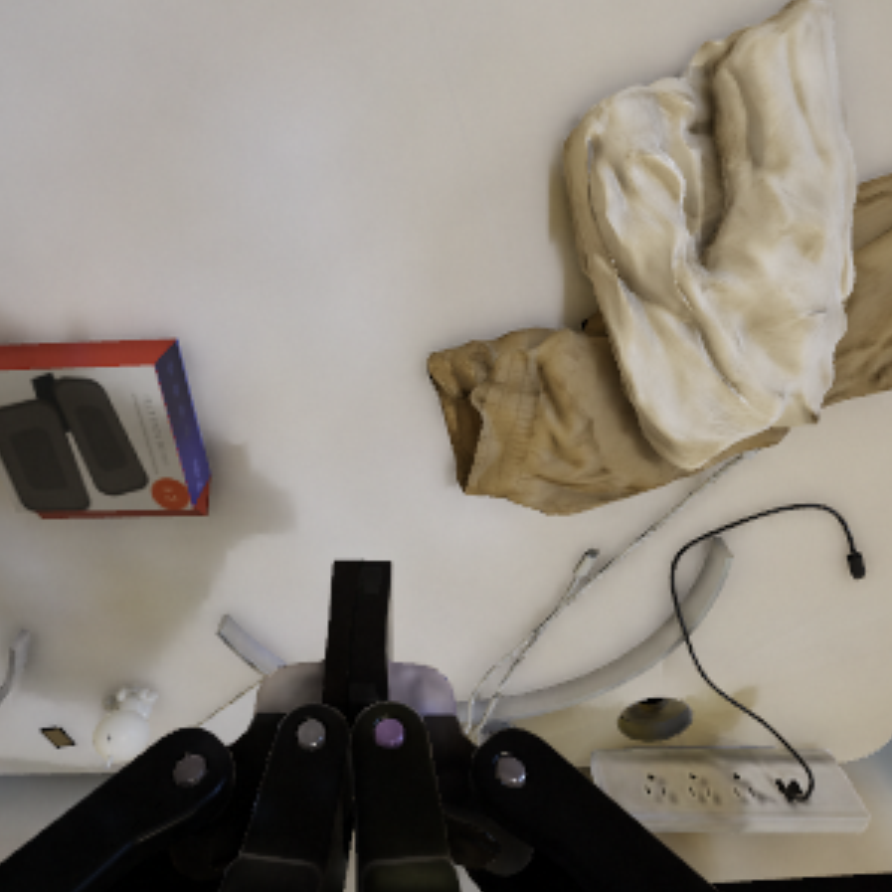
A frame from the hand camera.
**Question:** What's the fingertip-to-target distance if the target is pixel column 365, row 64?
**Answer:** About 288 millimetres

